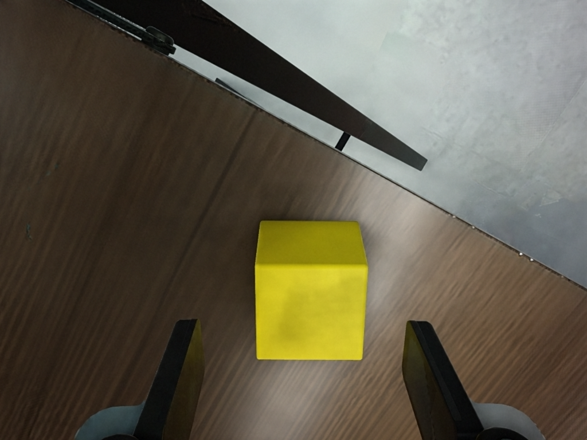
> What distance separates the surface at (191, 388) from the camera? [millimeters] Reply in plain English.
The surface at (191, 388) has a depth from the camera of 107 mm.
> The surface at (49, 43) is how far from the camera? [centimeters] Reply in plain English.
The surface at (49, 43) has a depth from the camera of 14.9 cm.
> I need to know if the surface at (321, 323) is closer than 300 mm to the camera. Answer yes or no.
Yes
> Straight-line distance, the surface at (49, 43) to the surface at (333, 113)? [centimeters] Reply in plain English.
The distance from the surface at (49, 43) to the surface at (333, 113) is 30.1 cm.
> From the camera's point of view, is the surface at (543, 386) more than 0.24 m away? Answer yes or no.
No
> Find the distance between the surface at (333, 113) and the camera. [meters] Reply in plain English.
The estimated depth of the surface at (333, 113) from the camera is 0.416 m.
